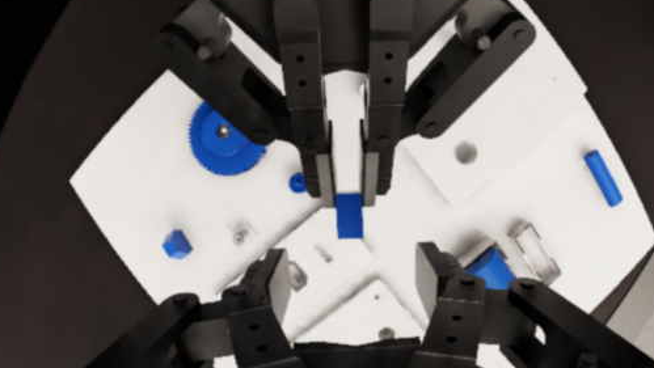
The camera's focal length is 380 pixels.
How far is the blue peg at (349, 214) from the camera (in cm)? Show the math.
Physical size ≈ 2.2 cm
Endpoints: (348, 190), (350, 238)
Apparent size = √((350 − 348)² + (238 − 190)²) = 48 px
Depth = focal length × physical size ÷ apparent size = 380 × 2.2 ÷ 48 = 17.4 cm
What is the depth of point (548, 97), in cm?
24.9
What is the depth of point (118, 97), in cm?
25.7
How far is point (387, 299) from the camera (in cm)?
26.9
